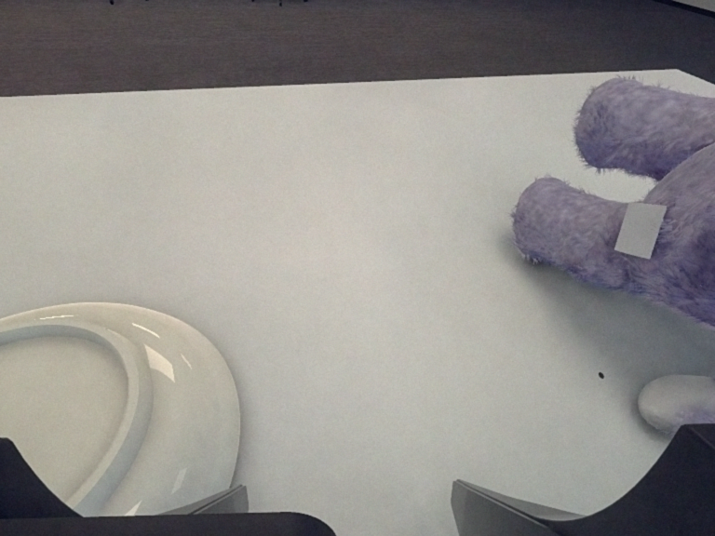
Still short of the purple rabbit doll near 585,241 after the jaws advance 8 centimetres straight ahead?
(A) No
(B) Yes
B
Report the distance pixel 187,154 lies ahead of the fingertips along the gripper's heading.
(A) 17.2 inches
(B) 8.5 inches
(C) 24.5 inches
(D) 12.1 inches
D
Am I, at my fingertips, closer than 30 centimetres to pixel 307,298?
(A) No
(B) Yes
B
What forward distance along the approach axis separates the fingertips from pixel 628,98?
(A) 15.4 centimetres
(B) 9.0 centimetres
A
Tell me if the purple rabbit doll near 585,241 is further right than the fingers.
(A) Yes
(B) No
A
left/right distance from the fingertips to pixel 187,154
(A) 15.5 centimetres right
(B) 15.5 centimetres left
B
